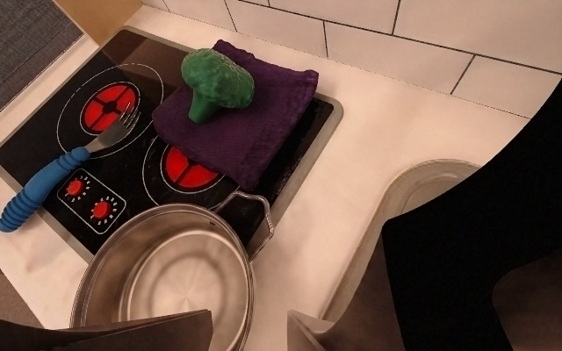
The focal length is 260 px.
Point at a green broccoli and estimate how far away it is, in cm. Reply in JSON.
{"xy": [219, 77], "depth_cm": 14.7}
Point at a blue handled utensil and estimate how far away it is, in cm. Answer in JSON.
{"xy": [50, 178], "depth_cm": 19.6}
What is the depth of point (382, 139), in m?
0.178
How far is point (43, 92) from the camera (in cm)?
27.3
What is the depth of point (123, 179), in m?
0.201
